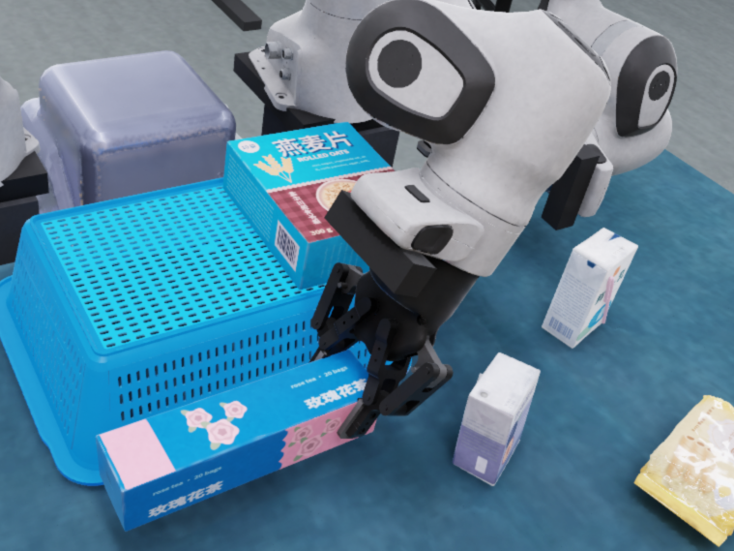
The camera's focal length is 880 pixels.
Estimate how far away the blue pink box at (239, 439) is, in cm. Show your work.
Real span ~ 7.0 cm
Edge pixels: (221, 393), (256, 479)
Span in the image = sqrt((256 - 221)**2 + (479 - 393)**2) = 93 px
Depth = focal length * real span / span in the image = 880 * 7.0 / 93 = 66.2 cm
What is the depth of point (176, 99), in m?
1.14
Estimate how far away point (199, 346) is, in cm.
71.8
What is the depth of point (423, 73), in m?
0.59
